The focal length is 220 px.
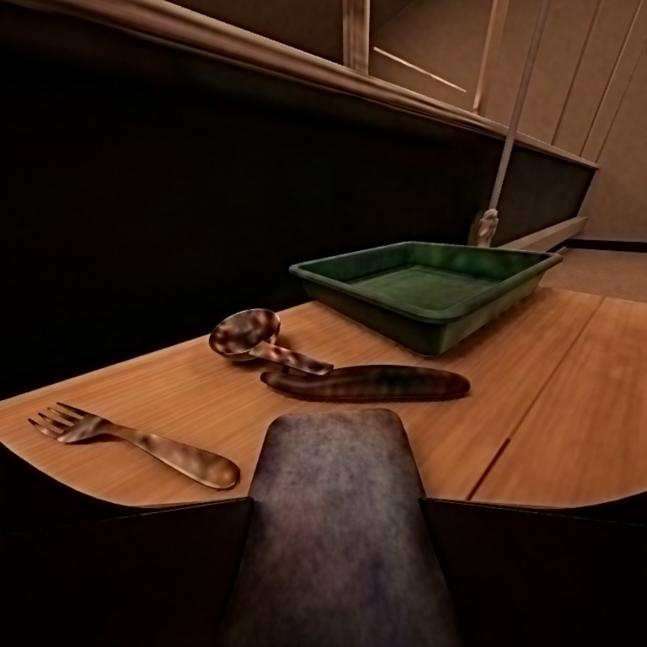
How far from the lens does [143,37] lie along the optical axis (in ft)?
0.85

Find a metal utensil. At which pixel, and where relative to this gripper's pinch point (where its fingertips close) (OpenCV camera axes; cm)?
(172,451), offset (-10.2, 0.7, 5.3)

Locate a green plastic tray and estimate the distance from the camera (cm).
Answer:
(482, 283), 40.1 cm

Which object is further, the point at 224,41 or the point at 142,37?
the point at 224,41

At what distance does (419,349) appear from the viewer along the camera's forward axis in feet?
0.73

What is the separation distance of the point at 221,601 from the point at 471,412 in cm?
17.5

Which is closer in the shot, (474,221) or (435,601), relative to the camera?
(435,601)

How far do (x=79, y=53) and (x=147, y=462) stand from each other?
1.390ft

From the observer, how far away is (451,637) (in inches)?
2.35

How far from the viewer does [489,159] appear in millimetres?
871

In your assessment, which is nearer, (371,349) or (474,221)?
(371,349)

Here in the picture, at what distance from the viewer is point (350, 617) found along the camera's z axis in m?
0.06

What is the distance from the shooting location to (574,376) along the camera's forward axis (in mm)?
191

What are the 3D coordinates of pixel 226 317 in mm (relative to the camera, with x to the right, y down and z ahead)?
(-191, -12, 433)

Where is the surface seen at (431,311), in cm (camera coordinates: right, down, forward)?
(9.3, -1.1, 19.0)

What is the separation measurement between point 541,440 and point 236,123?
1.695 feet

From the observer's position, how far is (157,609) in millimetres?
40

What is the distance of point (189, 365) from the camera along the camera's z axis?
24.0cm

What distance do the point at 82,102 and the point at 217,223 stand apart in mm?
176
